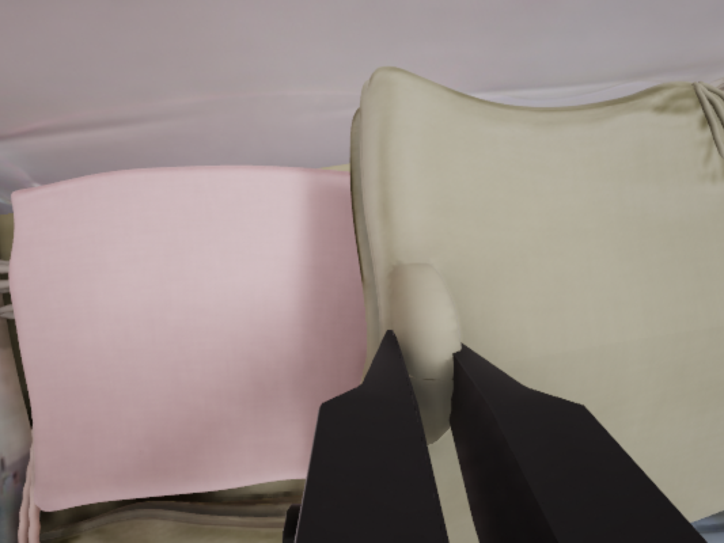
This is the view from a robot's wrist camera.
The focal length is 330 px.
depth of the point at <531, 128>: 10.4 cm
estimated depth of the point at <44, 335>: 15.4 cm
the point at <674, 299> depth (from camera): 10.5 cm
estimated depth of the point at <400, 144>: 9.1 cm
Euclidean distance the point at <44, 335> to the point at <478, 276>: 19.1 cm
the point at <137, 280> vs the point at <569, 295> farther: the point at <137, 280>
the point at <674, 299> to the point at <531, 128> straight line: 7.1 cm
